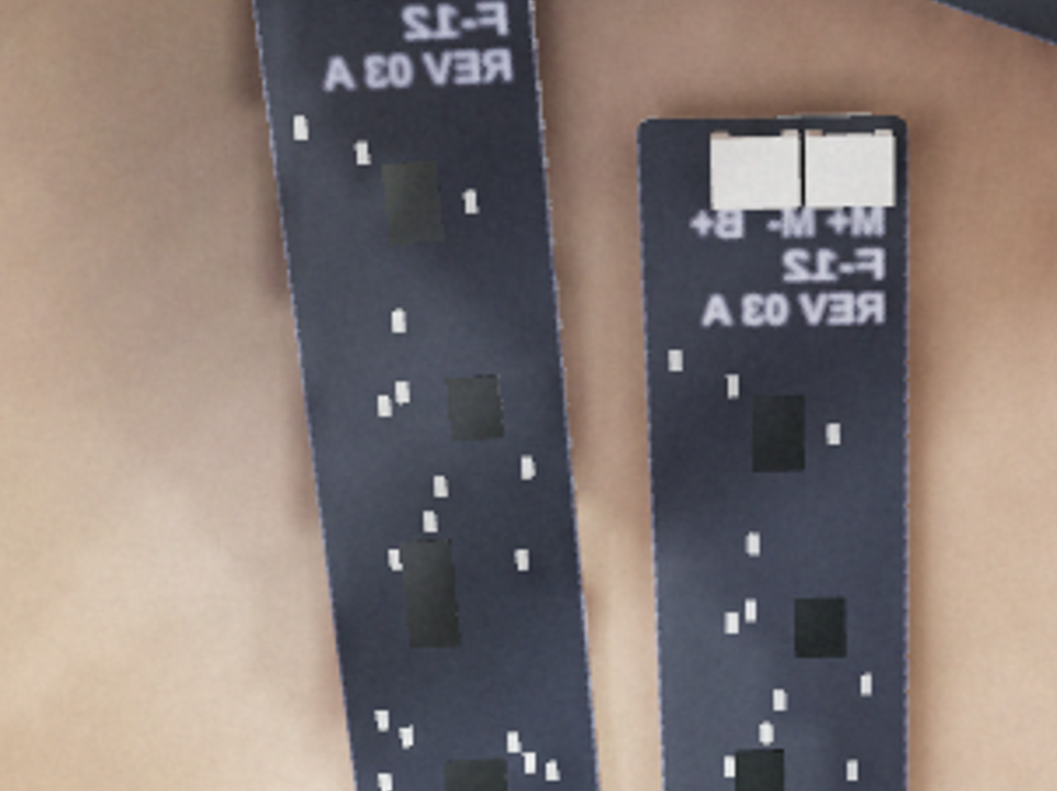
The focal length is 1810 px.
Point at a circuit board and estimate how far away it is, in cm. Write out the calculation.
Pixel: (442, 222)
Edges: (311, 454), (569, 430)
Size in pixels = sqrt((569 - 311)^2 + (454 - 430)^2) = 259 px
Actual size ≈ 2.0 cm
Distance = focal length * actual size / size in pixels = 1810 * 2.0 / 259 = 14.0 cm
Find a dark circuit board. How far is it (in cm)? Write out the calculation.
Pixel: (750, 306)
Edges: (658, 659), (905, 659)
Size in pixels = 905 - 658 = 247 px
Actual size ≈ 1.9 cm
Distance = focal length * actual size / size in pixels = 1810 * 1.9 / 247 = 13.9 cm
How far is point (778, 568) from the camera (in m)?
0.140
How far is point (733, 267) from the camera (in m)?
0.134
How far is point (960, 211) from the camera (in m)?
0.136
